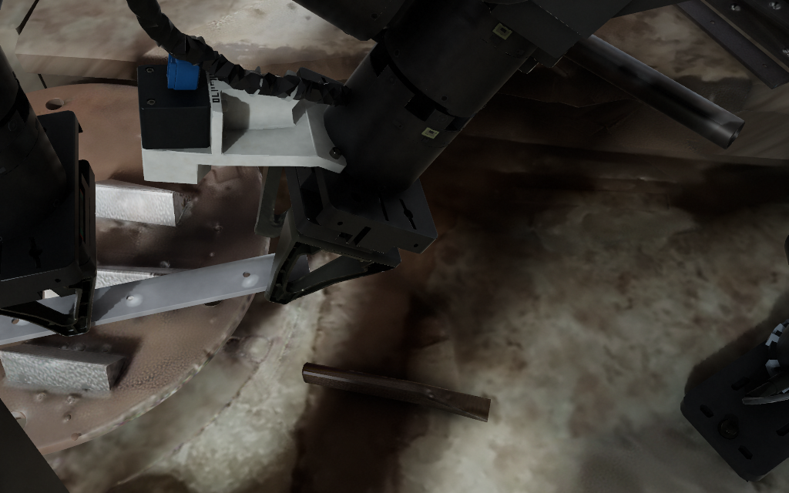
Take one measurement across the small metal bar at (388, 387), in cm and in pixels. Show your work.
Physical size ~ 13.7 cm
Endpoints: (302, 369), (489, 410)
Apparent size = sqrt((489 - 302)**2 + (410 - 369)**2) = 191 px
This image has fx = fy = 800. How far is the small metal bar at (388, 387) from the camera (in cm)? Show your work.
Distance from the camera = focal length * physical size / apparent size = 800 * 13.7 / 191 = 57.4 cm
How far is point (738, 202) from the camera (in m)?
0.689
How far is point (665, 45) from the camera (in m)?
0.660
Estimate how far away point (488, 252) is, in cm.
66.2
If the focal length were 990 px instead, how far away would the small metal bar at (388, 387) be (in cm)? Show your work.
Distance from the camera = focal length * physical size / apparent size = 990 * 13.7 / 191 = 71.0 cm
